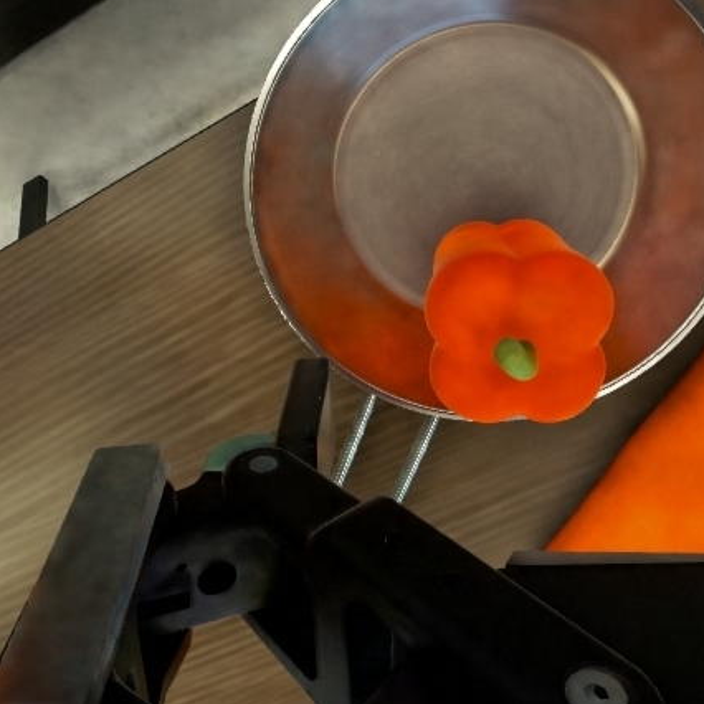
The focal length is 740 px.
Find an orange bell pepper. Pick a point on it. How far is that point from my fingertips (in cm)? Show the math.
Where the fingertips would meet: pixel (526, 368), depth ≈ 16.7 cm
Orange bell pepper: pixel (516, 309), depth ≈ 17.3 cm
Ahead = object depth - fingertip depth = 17.3 - 16.7 = 0.6 cm
Right of the fingertips ≈ -0.1 cm
Down from the fingertips ≈ -1.3 cm
Straight-line distance = √(ahead² + right² + down²) = √(0.6² + (-0.1)² + (-1.3)²) = 1.4 cm
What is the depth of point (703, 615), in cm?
8.3
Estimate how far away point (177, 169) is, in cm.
23.0
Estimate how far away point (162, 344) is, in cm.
24.7
